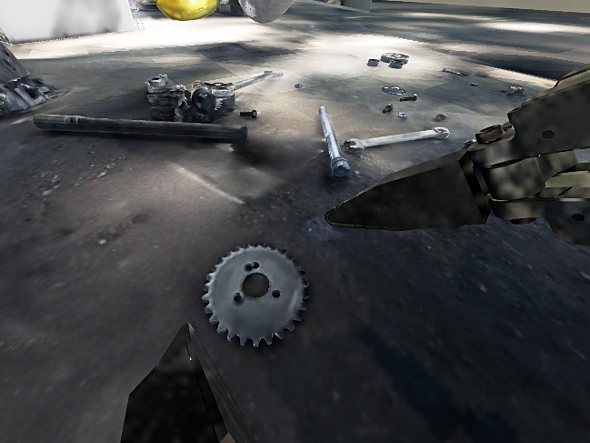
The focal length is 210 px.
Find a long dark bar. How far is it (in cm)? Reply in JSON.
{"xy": [118, 126], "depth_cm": 24.6}
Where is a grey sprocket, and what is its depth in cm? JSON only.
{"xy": [229, 314], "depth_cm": 11.5}
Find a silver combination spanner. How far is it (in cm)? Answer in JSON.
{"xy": [438, 132], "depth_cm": 26.6}
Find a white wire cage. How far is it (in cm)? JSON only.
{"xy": [65, 6], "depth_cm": 64.0}
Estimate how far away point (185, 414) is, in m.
0.03
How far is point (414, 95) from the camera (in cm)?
35.4
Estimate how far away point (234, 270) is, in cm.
13.3
